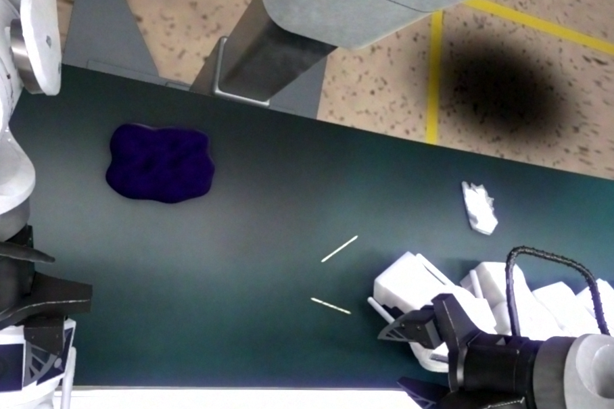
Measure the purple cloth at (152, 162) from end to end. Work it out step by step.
Real size ≈ 14.3 cm
Opposite edges: (111, 157), (215, 170)
Size in pixels = √((215 − 111)² + (170 − 157)²) = 105 px
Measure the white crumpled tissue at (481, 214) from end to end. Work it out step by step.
Real size ≈ 8.9 cm
Opposite edges: (476, 186), (485, 233)
Size in pixels = √((485 − 476)² + (233 − 186)²) = 48 px
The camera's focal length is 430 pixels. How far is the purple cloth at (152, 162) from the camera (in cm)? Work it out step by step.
Depth = focal length × real size ÷ size in pixels = 430 × 14.3 ÷ 105 = 58.6 cm
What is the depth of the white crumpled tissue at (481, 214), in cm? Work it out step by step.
Depth = focal length × real size ÷ size in pixels = 430 × 8.9 ÷ 48 = 79.7 cm
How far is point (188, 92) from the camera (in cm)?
63.2
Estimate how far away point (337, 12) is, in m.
0.421
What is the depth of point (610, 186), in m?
0.929
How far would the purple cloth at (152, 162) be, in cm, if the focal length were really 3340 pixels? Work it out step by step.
Depth = focal length × real size ÷ size in pixels = 3340 × 14.3 ÷ 105 = 454.9 cm
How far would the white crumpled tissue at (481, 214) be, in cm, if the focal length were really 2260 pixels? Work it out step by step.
Depth = focal length × real size ÷ size in pixels = 2260 × 8.9 ÷ 48 = 419.0 cm
